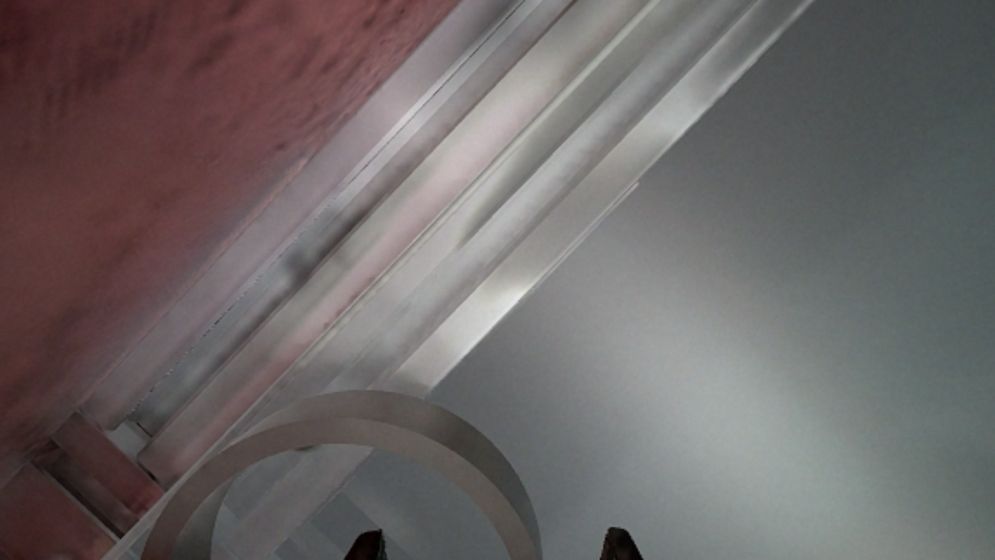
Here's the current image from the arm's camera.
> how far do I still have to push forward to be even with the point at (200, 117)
22 mm
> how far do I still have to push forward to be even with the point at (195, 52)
15 mm
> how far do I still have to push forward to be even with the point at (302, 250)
59 mm
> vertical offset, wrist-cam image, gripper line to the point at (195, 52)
88 mm up
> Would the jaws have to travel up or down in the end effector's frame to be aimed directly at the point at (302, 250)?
up
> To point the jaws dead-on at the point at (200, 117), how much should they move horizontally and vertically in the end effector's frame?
44 mm to the left, then 78 mm up
